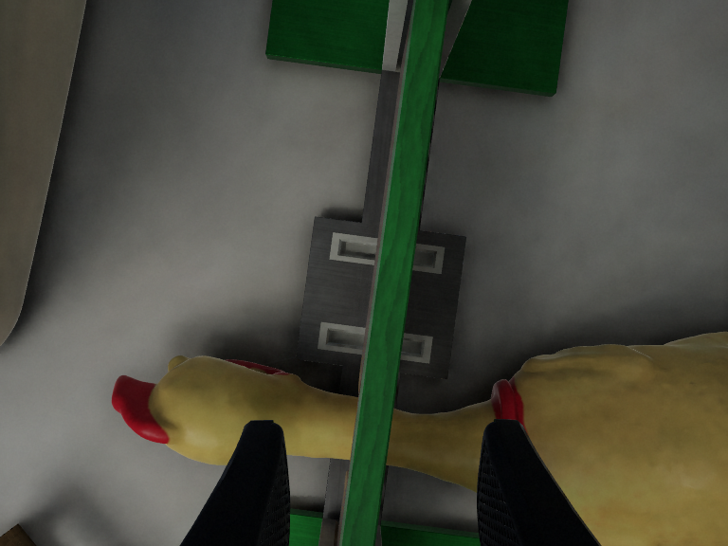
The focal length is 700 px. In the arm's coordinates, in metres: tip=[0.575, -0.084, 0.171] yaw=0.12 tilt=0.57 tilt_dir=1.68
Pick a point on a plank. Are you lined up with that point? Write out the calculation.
Plank: at (410, 189)
Where the gripper would land: (373, 380)
Error right in the image: about 0.011 m
Error up in the image: about 0.058 m
Image right, in the arm's axes = (cos(yaw), sin(yaw)) = (cos(0.12), sin(0.12)) = (0.993, 0.120)
Image up, in the arm's axes = (-sin(yaw), cos(yaw)) = (-0.120, 0.993)
Move = error right * image right + error up * image up = 0.011 * (0.993, 0.120) + 0.058 * (-0.120, 0.993) = (0.004, 0.059) m
New position = tip + move = (0.575, -0.084) + (0.004, 0.059) = (0.579, -0.025) m
Distance to move = sqrt(0.004^2 + 0.059^2) = 0.059 m
Lined up (within 0.02 m)? 0.059 >= 0.02, so no
